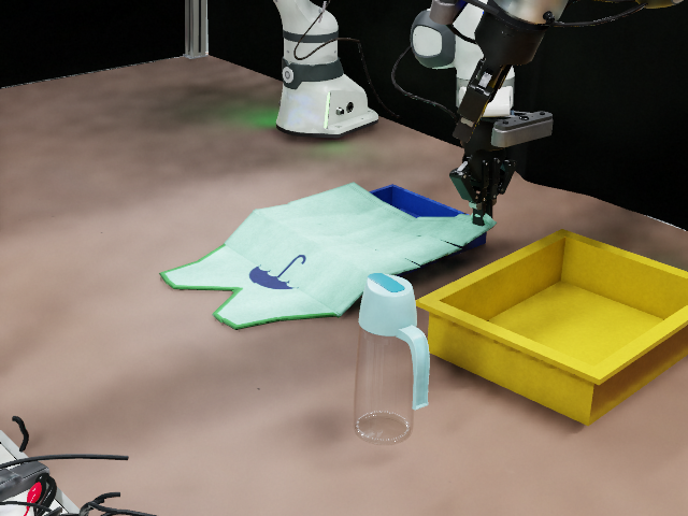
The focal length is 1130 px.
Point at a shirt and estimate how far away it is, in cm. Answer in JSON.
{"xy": [330, 255], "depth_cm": 172.2}
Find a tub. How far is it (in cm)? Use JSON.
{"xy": [568, 305], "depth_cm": 167.9}
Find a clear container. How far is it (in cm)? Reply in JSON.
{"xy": [390, 370], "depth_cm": 129.5}
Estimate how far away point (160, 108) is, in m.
2.52
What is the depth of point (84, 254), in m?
1.81
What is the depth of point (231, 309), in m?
1.64
